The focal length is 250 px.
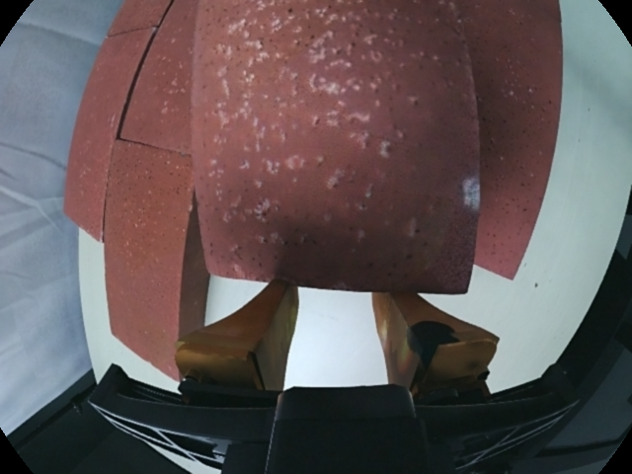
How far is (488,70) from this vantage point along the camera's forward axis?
0.117 m

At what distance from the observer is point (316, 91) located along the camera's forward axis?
0.083 m

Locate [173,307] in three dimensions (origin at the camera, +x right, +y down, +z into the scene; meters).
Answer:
(-0.128, 0.064, 0.198)

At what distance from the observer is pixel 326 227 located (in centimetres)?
9.5

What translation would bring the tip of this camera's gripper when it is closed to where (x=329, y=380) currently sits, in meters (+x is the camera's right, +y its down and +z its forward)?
(0.004, 0.129, 0.111)

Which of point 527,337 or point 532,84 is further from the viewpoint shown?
point 527,337

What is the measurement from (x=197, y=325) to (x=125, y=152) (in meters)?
0.188

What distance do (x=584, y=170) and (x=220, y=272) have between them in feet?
1.085

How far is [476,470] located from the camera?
199 millimetres

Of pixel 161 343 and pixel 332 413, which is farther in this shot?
pixel 161 343

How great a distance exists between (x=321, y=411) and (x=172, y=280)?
0.673ft

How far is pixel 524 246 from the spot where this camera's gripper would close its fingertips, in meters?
0.137

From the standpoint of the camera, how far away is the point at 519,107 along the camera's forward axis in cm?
11.8

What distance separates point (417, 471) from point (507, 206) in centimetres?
16.8

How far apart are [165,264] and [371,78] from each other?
0.668ft

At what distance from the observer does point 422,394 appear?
6.0 centimetres

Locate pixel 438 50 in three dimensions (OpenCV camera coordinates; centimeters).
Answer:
(4.3, -6.6, 6.5)

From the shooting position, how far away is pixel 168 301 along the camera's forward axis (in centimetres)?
19.8

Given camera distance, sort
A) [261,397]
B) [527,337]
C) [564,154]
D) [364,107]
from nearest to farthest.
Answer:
[261,397] → [364,107] → [564,154] → [527,337]

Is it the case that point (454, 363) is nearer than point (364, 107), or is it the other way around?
point (454, 363)

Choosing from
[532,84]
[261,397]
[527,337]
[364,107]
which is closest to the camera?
[261,397]

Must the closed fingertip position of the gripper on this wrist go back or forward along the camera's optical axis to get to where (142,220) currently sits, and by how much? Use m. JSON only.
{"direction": "forward", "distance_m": 0.060}

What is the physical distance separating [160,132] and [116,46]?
161 millimetres

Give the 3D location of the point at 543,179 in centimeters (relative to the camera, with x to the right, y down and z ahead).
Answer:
(15.9, -4.0, 12.4)

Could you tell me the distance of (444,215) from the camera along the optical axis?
0.267 feet

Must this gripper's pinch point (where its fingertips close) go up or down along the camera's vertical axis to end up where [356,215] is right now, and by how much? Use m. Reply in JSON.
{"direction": "up", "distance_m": 0.030}

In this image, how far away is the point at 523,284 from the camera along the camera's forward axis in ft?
0.600
